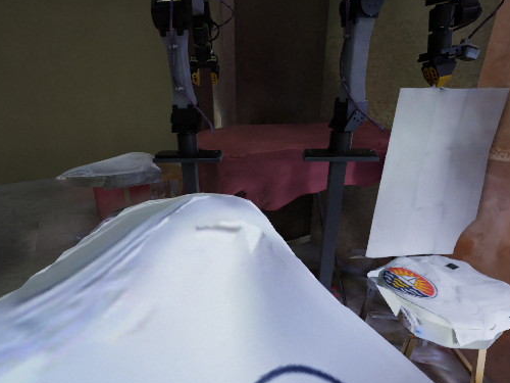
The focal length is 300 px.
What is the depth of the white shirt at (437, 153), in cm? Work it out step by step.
Actual span: about 55.5 cm
Edges: (404, 255), (459, 89)
Span in pixels = sqrt((459 - 404)^2 + (255 - 89)^2) = 175 px
Distance = focal length * actual span / span in pixels = 300 * 55.5 / 175 = 95.1 cm
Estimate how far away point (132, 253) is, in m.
0.193
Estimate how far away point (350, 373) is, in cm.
14.3
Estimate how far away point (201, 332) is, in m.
0.156
